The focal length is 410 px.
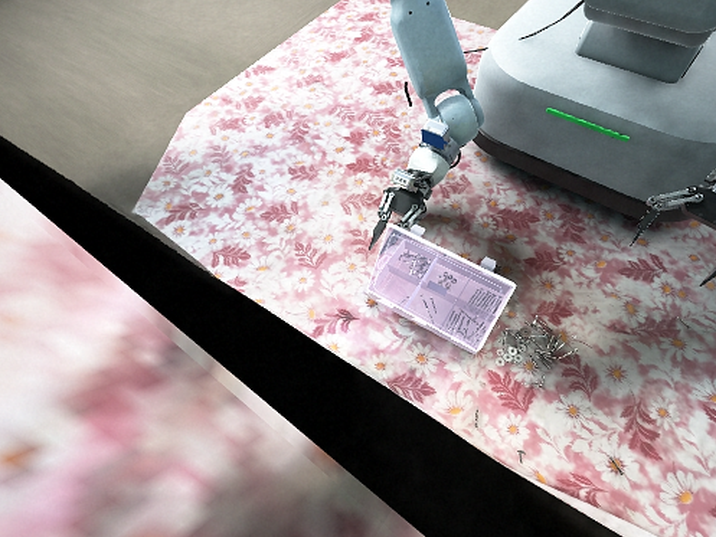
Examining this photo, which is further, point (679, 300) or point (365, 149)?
point (365, 149)

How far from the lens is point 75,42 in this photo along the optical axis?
1494mm

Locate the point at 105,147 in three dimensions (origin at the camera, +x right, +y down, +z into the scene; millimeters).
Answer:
(-730, -348, 1173)

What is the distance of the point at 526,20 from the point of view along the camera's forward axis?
93.0 cm

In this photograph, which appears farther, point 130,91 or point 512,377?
point 130,91

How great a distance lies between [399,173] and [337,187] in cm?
33.9

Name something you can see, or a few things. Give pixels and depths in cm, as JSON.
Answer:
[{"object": "plastic organizer box", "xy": [404, 268], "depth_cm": 76.3}]

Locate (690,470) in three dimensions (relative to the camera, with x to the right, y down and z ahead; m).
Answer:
(0.537, 0.327, 0.672)

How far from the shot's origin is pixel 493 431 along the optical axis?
716 millimetres

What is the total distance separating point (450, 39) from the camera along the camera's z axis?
739 mm

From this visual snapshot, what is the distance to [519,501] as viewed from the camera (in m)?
0.659

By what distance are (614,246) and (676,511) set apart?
1.647 feet

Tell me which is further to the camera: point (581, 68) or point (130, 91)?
point (130, 91)

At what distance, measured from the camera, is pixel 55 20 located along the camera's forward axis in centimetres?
158.9

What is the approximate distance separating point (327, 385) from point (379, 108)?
812 mm

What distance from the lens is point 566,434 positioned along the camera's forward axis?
0.709 meters

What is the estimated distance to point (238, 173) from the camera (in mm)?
1087

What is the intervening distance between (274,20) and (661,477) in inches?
66.17
